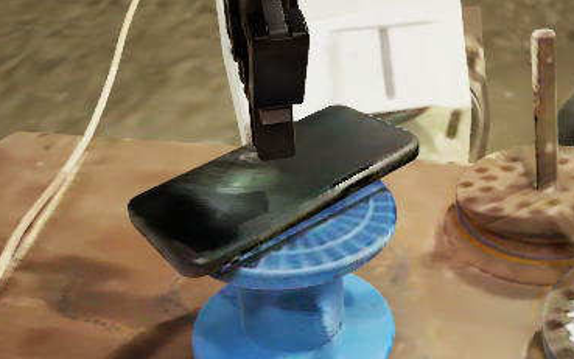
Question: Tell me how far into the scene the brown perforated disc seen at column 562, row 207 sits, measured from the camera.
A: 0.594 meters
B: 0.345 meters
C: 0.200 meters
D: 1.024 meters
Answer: A

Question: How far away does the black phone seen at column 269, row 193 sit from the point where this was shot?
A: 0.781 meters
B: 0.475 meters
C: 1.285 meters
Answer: B

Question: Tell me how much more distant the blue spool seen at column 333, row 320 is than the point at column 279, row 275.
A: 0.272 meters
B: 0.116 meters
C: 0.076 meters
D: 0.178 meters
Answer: C

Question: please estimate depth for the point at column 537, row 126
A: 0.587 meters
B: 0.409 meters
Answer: A

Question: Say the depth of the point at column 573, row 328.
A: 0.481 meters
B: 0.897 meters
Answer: A

